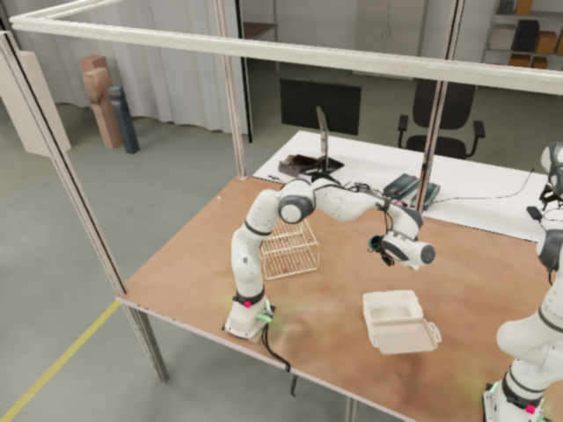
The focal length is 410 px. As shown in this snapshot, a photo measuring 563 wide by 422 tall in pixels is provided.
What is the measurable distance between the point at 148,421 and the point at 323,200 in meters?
1.639

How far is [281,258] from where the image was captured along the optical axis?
2095 millimetres

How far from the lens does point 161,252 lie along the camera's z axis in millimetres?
2201

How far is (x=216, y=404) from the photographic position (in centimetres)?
226.4

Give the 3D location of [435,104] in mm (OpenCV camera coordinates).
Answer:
(717, -499, 1935)

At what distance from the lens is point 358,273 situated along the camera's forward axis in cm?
201.8

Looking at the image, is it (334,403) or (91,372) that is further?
(91,372)

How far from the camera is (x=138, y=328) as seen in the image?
212.3 cm

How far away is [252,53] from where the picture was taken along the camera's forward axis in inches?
36.10

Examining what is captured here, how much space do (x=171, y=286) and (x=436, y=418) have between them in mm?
1264

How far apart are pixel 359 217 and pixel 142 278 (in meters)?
1.216

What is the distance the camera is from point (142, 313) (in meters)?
2.050

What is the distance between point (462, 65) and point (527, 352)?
0.924m

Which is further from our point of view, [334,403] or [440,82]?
[334,403]

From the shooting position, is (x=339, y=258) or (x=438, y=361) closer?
(x=438, y=361)

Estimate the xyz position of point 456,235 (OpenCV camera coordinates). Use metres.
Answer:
(0.938, 0.129, 2.216)

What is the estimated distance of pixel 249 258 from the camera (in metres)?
1.555

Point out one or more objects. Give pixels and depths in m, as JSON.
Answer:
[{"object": "white storage box", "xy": [398, 322], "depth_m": 1.656}, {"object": "screen", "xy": [323, 107], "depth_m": 2.558}]
